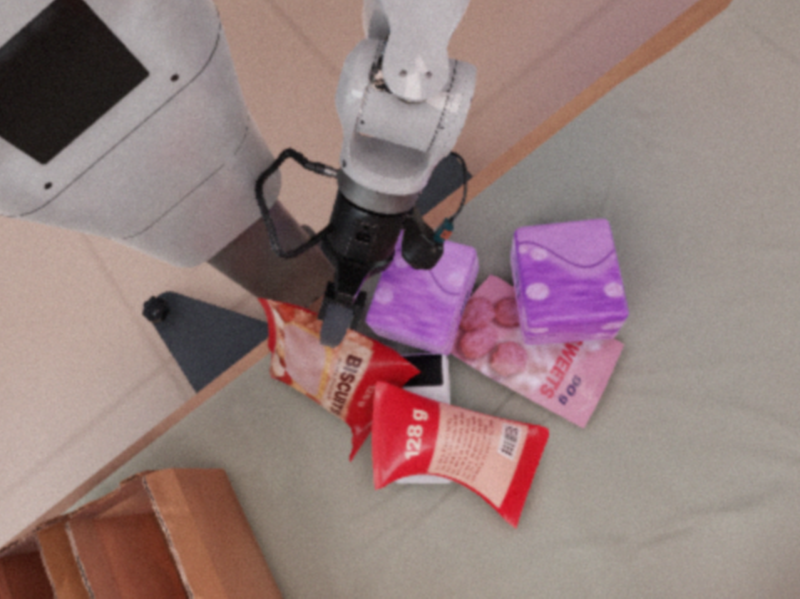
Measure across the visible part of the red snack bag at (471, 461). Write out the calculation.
Physical span ≈ 17.9 cm
Edge pixels: (371, 433), (532, 478)
Span in pixels = √((532 − 371)² + (478 − 433)²) = 167 px
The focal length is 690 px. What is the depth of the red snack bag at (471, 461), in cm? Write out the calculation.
Distance = focal length × physical span ÷ span in pixels = 690 × 17.9 ÷ 167 = 74.0 cm
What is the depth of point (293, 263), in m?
0.85
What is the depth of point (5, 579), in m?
0.76
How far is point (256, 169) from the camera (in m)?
0.61
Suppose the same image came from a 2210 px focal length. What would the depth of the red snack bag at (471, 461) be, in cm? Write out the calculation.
Distance = focal length × physical span ÷ span in pixels = 2210 × 17.9 ÷ 167 = 236.9 cm
